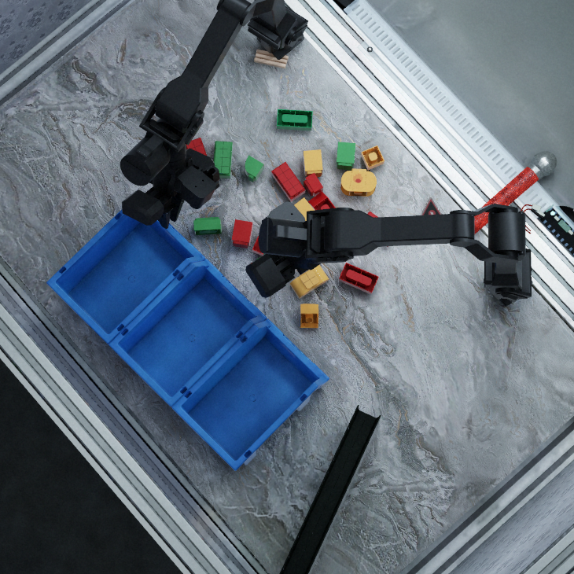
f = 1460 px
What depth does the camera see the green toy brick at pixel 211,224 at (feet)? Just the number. 8.5
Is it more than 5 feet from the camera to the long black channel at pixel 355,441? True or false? True.
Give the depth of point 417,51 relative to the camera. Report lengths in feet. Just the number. 8.8
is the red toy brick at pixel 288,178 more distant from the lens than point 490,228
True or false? True.
